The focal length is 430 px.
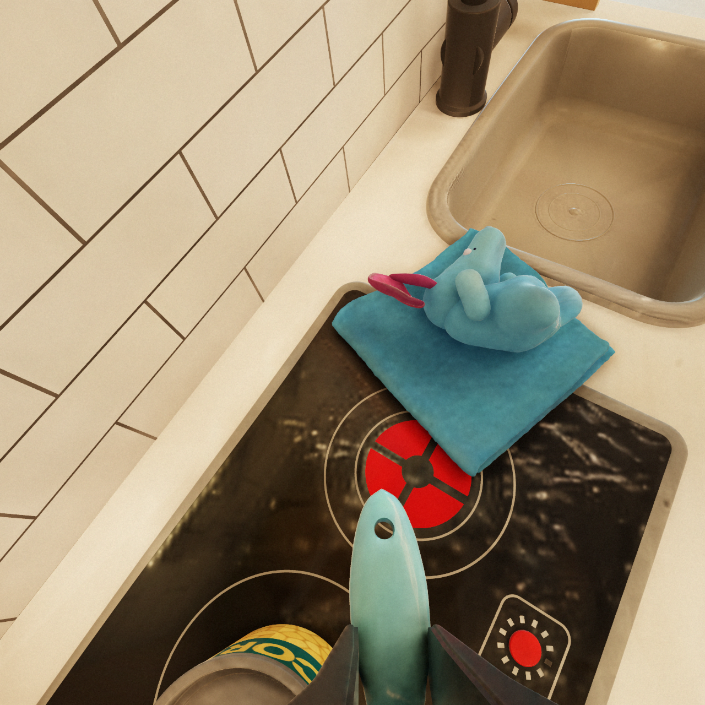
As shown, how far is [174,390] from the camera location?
8.91 inches

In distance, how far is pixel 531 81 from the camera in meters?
0.330

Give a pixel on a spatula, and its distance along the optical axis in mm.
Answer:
(394, 574), 107 mm

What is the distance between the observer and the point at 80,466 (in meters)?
0.193

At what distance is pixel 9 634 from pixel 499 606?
8.86 inches

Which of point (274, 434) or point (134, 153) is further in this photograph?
point (274, 434)

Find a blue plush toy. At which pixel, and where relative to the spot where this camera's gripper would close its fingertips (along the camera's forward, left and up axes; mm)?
[504, 315], offset (82, -58, 86)

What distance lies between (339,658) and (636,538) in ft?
0.553

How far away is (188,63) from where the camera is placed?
149 millimetres

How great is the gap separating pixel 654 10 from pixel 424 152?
23.2cm

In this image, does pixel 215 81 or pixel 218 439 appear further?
pixel 218 439

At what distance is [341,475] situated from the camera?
0.689ft

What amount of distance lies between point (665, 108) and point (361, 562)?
42.9 cm

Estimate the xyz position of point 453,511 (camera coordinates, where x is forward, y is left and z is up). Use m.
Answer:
(0.198, -0.047, -0.074)

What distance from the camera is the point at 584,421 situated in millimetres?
209

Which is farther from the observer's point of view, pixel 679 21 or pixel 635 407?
pixel 679 21

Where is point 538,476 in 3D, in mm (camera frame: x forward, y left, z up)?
(201, -87, -58)

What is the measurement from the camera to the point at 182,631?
0.189 m

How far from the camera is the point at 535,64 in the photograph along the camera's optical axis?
0.322 metres
